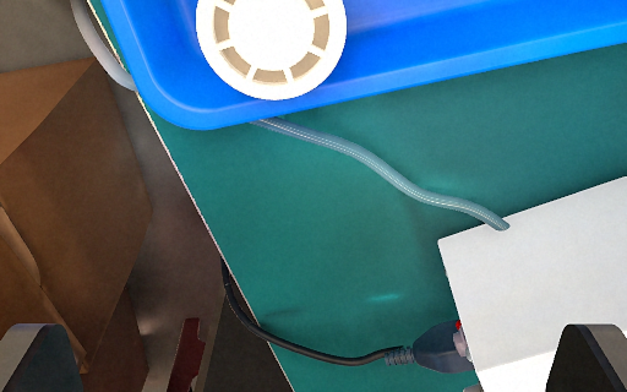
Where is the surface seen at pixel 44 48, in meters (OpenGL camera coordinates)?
(-0.500, 0.275, -1.013)

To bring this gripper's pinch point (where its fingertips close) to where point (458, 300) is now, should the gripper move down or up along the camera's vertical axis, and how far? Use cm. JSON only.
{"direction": "down", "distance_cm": 2.7}

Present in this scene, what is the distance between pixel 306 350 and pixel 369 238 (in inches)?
3.46

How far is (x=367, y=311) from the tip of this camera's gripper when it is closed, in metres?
0.27

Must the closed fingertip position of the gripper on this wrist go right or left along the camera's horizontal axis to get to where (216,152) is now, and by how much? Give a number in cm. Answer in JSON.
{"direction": "left", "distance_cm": 5.4}

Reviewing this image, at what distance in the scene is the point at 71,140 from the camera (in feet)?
2.85

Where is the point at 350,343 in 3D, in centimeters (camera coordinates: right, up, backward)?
(2.6, -10.1, -37.5)

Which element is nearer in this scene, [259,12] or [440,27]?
[259,12]

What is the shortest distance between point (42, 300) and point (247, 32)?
65.9 centimetres

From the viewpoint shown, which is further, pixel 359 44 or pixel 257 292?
pixel 257 292

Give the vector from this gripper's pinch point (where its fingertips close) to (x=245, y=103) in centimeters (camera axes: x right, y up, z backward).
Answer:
(-3.2, 6.9, -15.3)

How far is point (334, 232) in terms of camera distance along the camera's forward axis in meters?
0.33

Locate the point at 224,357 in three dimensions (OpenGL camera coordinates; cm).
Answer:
(-13.3, -24.0, -81.3)

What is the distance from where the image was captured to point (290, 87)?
21.8 centimetres

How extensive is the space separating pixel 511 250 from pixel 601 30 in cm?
11.6

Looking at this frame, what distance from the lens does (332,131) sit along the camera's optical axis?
0.29m

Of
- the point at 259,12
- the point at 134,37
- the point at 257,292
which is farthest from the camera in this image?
the point at 257,292

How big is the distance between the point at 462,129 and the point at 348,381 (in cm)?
20.7

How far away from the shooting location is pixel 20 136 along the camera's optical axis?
0.75 meters

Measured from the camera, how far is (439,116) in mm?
286

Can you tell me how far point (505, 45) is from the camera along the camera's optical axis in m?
0.24

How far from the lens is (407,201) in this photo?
12.34 inches

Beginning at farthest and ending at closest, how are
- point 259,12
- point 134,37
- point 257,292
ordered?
1. point 257,292
2. point 134,37
3. point 259,12

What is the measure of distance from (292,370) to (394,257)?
122mm

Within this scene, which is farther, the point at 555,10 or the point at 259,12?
the point at 555,10

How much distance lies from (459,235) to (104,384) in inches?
43.02

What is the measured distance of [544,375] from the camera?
238 mm
